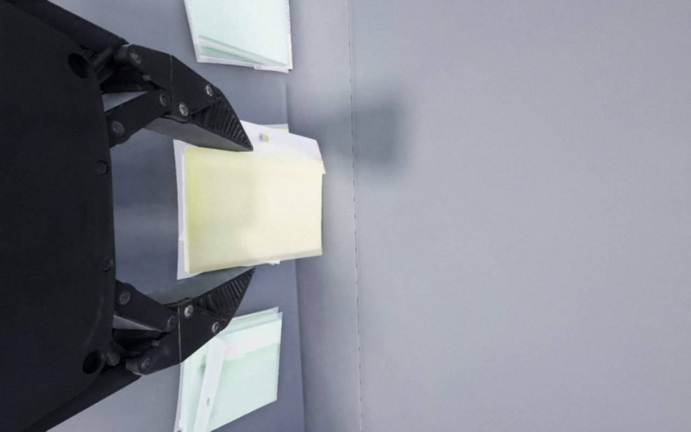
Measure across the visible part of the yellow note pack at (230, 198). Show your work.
Real size ≈ 10.4 cm
Opposite edges: (178, 200), (321, 196)
Size in the image = √((321 − 178)² + (200 − 196)²) = 143 px
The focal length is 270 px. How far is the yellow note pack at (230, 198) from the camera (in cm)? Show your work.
Distance from the camera = focal length × real size ÷ size in the image = 270 × 10.4 ÷ 143 = 19.6 cm
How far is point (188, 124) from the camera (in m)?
0.12
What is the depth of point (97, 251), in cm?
6.5
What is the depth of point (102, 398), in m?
0.09
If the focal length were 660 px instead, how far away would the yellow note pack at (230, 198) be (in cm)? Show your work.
Distance from the camera = focal length × real size ÷ size in the image = 660 × 10.4 ÷ 143 = 48.0 cm
